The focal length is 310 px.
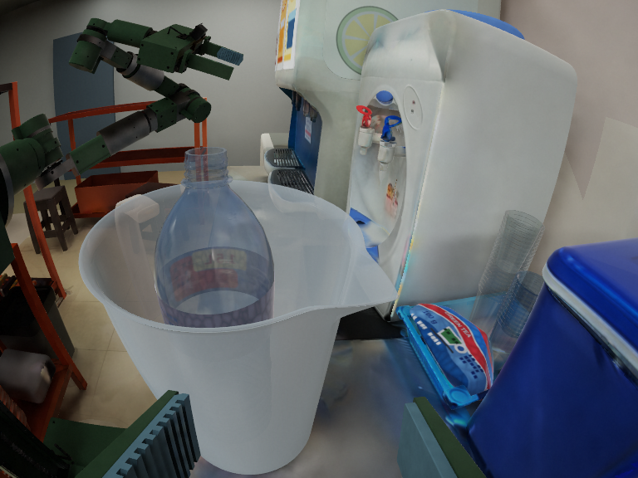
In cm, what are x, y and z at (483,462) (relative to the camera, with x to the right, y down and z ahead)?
(20.0, 27.3, 27.3)

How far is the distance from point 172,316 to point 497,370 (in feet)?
1.57

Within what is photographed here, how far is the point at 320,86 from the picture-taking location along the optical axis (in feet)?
1.99

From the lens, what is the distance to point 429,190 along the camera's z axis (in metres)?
0.40

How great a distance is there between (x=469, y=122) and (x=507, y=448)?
0.40m

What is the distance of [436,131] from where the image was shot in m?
0.36

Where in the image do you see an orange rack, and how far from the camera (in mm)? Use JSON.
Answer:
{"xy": [30, 200], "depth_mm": 1180}

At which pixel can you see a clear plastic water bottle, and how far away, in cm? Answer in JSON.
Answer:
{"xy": [193, 246], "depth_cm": 17.7}

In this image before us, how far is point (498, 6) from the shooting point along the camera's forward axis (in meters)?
0.56

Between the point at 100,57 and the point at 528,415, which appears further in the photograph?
the point at 100,57

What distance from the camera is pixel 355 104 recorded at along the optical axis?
63.9 centimetres

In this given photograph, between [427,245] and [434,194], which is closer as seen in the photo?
[434,194]

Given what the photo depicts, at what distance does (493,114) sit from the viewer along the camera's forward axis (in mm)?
361

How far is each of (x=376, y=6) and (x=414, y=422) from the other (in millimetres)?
728

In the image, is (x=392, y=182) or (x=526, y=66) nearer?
(x=526, y=66)

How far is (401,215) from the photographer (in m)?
0.45

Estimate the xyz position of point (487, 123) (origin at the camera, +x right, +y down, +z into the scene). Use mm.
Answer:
(232, -160, 365)

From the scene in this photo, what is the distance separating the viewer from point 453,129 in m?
0.36

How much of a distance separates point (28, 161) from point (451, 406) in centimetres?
75.2
